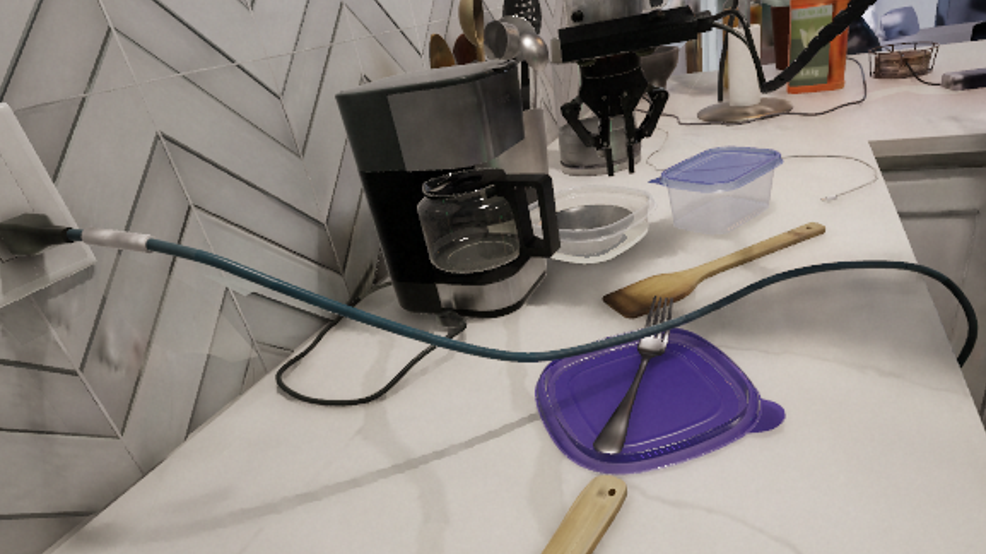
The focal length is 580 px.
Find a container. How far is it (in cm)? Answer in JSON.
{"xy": [754, 195], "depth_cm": 76.0}
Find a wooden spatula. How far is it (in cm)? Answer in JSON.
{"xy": [583, 525], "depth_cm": 37.2}
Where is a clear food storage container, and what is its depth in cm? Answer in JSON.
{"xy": [588, 243], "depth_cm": 71.1}
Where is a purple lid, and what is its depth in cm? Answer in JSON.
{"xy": [573, 397], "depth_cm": 50.0}
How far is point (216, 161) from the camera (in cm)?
55.4
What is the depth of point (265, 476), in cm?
47.7
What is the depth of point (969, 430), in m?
0.402
